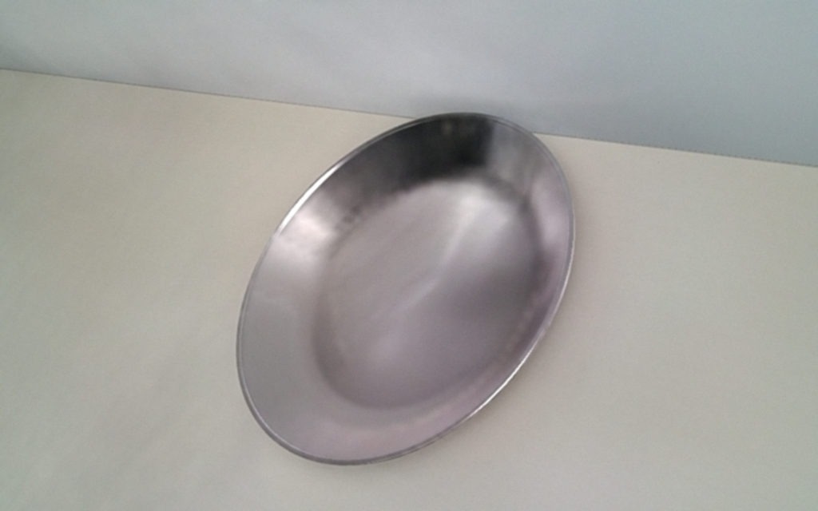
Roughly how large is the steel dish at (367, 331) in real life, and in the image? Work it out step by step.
Physical size ≈ 19.4 cm
Edges: (263, 431), (547, 147)
Apparent size = √((547 − 263)² + (431 − 147)²) = 402 px
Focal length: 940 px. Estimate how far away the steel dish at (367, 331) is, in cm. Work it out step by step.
Depth = focal length × physical size ÷ apparent size = 940 × 19.4 ÷ 402 = 45.4 cm
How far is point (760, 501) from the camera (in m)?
0.335
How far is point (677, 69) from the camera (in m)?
0.379
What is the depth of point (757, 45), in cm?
34.1
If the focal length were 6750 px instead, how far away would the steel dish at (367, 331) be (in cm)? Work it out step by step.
Depth = focal length × physical size ÷ apparent size = 6750 × 19.4 ÷ 402 = 325.7 cm
